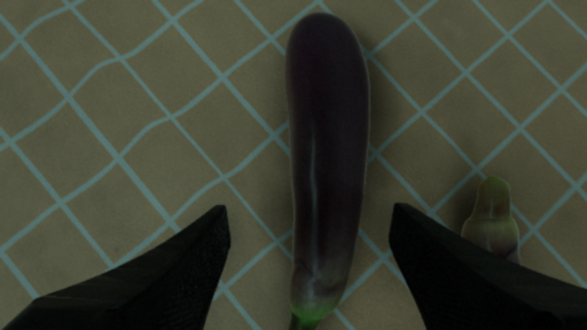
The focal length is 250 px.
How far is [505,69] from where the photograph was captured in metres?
0.160

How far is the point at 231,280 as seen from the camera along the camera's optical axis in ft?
0.461

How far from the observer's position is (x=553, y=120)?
15.7 cm

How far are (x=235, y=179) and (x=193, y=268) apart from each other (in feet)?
0.230

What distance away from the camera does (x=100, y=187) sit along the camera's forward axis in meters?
0.143

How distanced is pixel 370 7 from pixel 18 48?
0.218 meters

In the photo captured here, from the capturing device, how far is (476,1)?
0.164m

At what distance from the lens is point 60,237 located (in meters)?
0.140

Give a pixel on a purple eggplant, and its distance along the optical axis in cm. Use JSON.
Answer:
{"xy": [342, 134], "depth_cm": 10.9}

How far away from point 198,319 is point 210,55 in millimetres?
140

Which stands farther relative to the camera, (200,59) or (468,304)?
(200,59)

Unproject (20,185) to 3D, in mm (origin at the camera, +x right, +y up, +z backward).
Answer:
(-156, -11, -142)

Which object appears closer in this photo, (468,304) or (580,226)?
(468,304)

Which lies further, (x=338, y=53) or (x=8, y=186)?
(x=8, y=186)

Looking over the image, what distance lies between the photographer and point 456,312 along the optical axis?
71 millimetres

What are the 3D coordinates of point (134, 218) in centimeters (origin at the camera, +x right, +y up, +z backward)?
(-9.1, -3.0, -14.2)

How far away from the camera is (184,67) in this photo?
0.152m

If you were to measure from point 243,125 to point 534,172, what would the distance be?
0.181 meters
